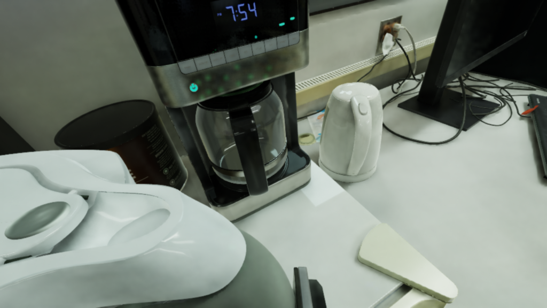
[request] Which would the camera see as farther away: point (182, 78) or point (250, 270)?
[reply] Point (182, 78)
[request] Looking at this photo, what's the depth of the black cable located at (463, 120)? (in m)
[reply] 0.702m
[request] Camera-to-point (137, 241) range? (in m)
[reply] 0.060m
[request] Is point (546, 302) nearer to the point the photo was taken from than point (487, 241)? Answer yes or no.
[reply] Yes
[request] Quick one: depth of the white electric kettle located at (349, 106)? (in m)
[reply] 0.489m
[request] camera to point (140, 41) longer than camera to point (487, 152)? Answer yes or no.
[reply] No
[request] I'm wondering how far the black cable located at (463, 120) is from the white electric kettle located at (349, 106). (in m)
[reply] 0.483m
